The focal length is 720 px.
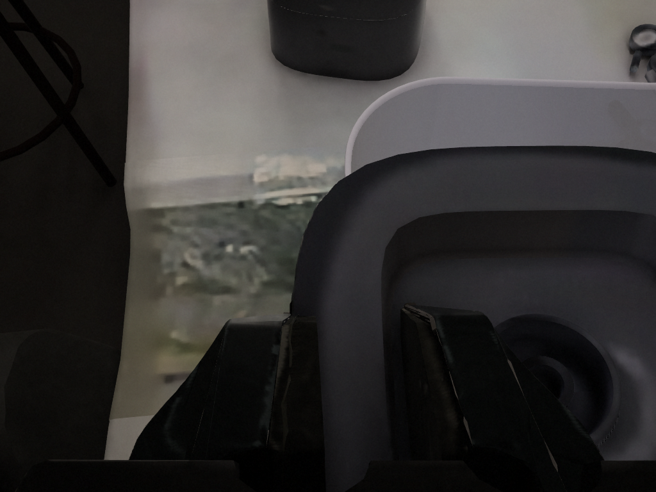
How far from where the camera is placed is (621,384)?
0.110 m

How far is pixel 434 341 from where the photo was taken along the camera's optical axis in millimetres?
79

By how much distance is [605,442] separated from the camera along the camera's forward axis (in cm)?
10.6

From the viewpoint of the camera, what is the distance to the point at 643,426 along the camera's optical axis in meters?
0.107

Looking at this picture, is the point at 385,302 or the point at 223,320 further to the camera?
the point at 223,320

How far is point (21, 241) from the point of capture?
1.206 meters

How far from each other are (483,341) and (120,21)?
1529 mm

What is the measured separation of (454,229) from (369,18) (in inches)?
9.45

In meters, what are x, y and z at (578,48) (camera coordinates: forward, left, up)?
(0.377, -0.132, 0.104)

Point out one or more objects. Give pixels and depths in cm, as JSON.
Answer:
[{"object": "small round pronged fitting", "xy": [645, 41], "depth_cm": 36.8}]

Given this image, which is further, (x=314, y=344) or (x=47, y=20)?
(x=47, y=20)

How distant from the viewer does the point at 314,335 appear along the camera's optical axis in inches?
3.15

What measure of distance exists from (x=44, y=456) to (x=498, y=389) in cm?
34.6

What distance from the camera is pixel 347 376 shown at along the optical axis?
0.325ft

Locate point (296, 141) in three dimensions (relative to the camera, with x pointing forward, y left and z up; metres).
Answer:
(0.351, 0.015, 0.051)

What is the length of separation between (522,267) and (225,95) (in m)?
0.273

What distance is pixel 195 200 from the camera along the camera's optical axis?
0.335 m

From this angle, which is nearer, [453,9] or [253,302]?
[253,302]
